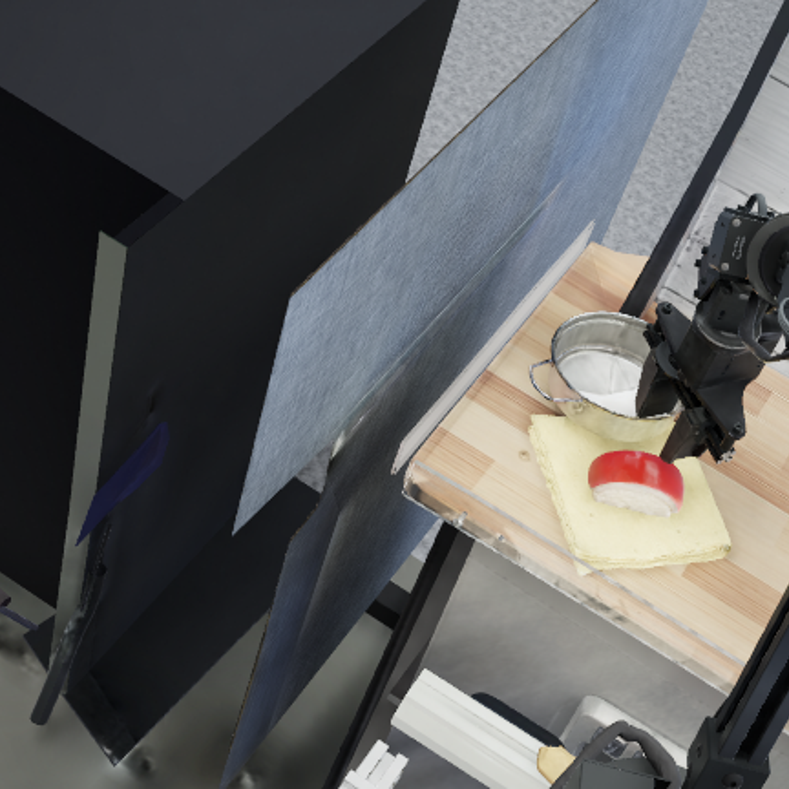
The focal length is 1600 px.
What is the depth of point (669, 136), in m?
2.23
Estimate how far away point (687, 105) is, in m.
2.29
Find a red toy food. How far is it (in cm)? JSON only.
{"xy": [607, 472], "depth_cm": 96.6}
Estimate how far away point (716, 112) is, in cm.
229.5
